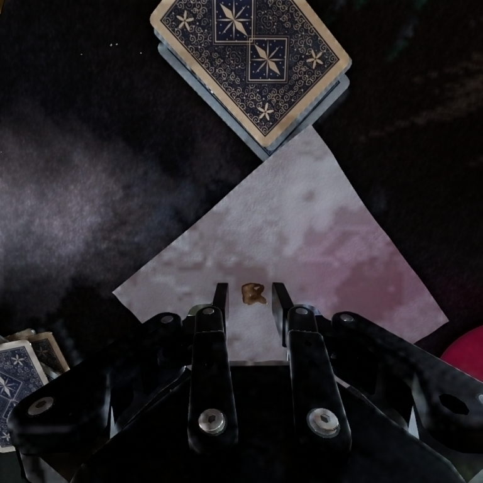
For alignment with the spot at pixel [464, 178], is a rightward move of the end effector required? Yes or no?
yes
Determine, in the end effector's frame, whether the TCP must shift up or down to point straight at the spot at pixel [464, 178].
up
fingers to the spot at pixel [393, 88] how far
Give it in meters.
0.148 m
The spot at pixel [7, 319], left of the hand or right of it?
left
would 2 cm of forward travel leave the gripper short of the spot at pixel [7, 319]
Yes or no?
no
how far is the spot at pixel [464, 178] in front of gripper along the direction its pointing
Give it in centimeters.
0.7 cm
